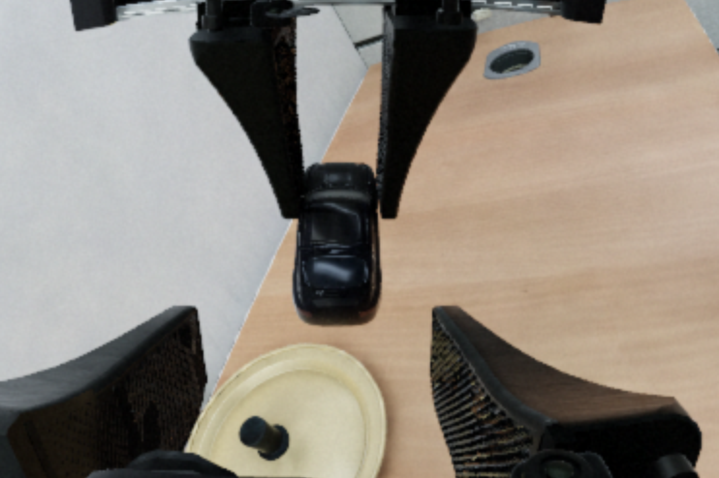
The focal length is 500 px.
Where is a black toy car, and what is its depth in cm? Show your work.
Location: (326, 248)
Endpoints: (296, 244), (379, 244)
Apparent size = 379 - 296 = 83 px
Actual size ~ 2.7 cm
Depth = focal length * actual size / apparent size = 500 * 2.7 / 83 = 16.3 cm
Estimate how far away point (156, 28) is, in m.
0.385
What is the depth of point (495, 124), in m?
0.479
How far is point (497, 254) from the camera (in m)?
0.364
